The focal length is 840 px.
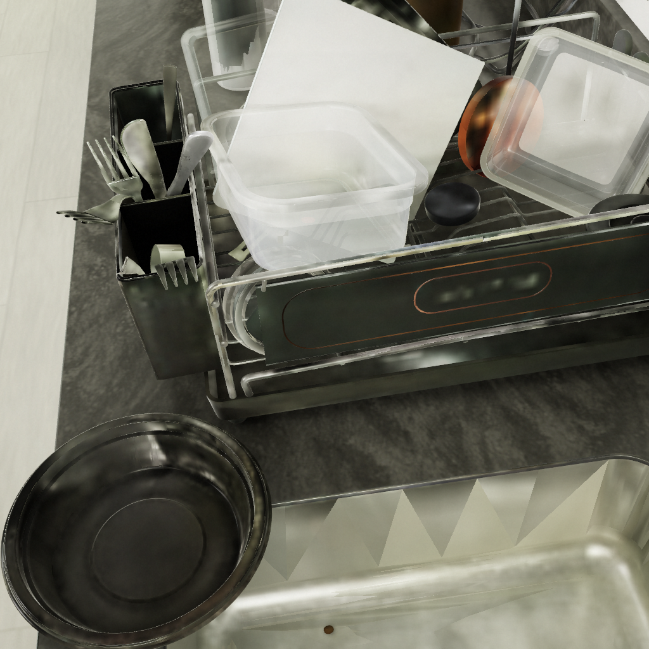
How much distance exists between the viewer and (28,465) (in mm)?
1708

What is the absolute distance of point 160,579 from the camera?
1.952ft

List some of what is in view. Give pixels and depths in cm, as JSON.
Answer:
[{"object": "fork", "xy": [128, 187], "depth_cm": 61.3}, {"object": "black lid", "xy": [438, 199], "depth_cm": 72.7}, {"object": "upright knife", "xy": [144, 162], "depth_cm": 59.9}, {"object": "round black dish", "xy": [143, 555], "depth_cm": 60.8}]

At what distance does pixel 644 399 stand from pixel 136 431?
40.8cm

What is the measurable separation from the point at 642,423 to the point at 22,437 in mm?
1404

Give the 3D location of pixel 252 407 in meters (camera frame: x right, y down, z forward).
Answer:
(-0.056, 0.065, 0.662)

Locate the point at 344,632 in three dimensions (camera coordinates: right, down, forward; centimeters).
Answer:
(1.7, 26.1, 71.4)

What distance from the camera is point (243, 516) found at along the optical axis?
2.010ft

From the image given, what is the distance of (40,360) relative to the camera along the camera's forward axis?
190.0 cm

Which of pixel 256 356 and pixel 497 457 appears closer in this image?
pixel 497 457

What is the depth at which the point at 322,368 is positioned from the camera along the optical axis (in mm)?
702

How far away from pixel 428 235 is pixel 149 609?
424 millimetres

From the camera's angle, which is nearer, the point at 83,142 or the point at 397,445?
the point at 397,445

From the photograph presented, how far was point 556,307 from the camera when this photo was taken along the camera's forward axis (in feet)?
2.13

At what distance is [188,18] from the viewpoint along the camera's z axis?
1.17 meters

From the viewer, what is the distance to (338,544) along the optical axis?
690 mm

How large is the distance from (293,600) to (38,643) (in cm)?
23.0
